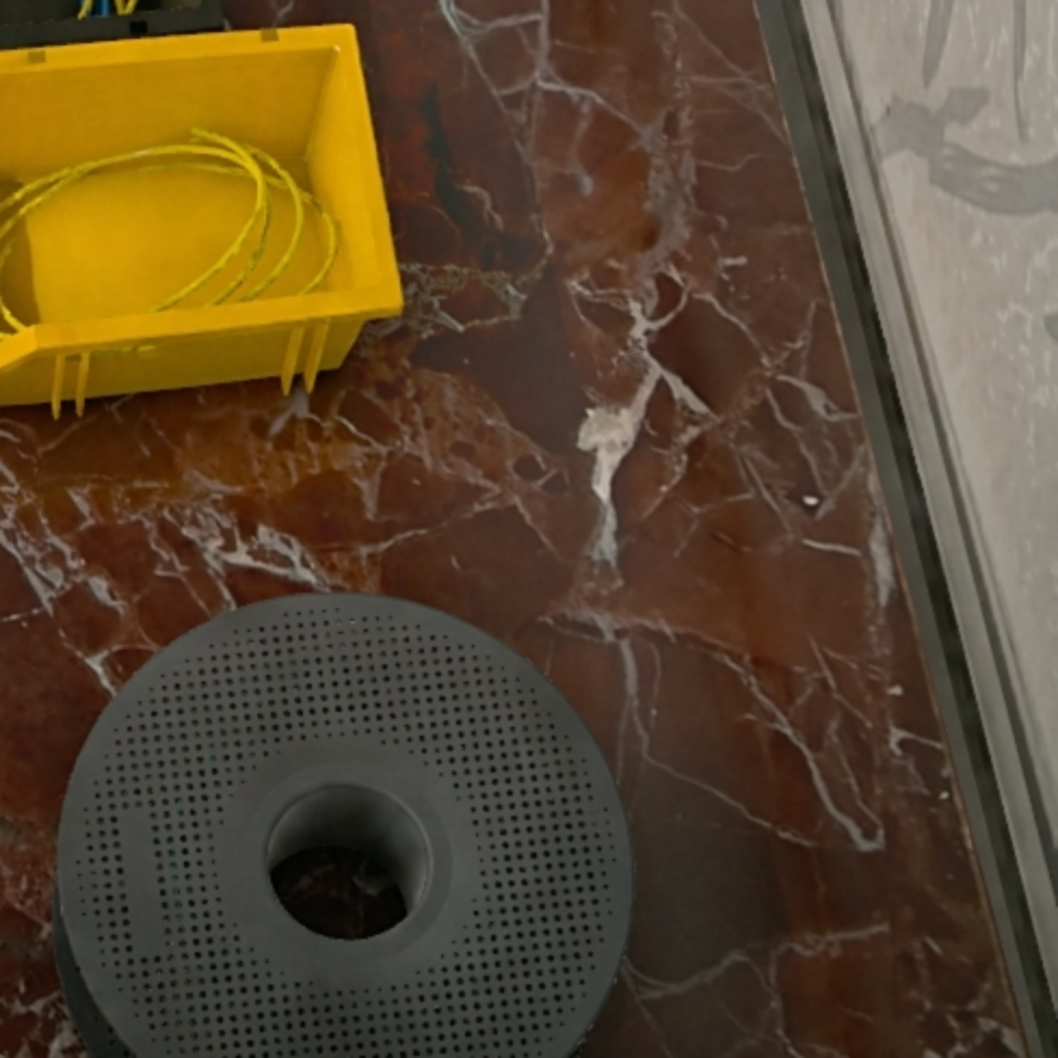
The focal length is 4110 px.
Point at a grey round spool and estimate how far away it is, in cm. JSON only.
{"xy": [459, 784], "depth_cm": 142.3}
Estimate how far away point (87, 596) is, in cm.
151.8
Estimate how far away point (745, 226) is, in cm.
160.6
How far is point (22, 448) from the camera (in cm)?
154.3
